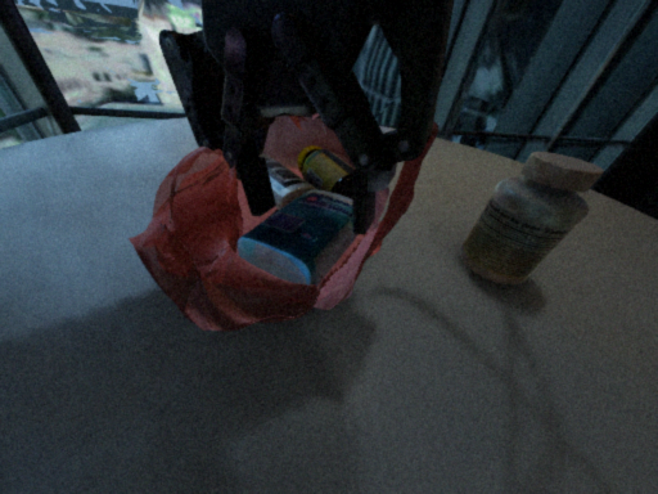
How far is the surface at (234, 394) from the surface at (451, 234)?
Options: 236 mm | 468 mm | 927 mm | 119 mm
236 mm
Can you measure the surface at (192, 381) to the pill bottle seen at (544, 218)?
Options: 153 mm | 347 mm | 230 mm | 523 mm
230 mm
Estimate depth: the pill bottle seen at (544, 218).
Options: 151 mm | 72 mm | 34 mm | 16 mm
151 mm
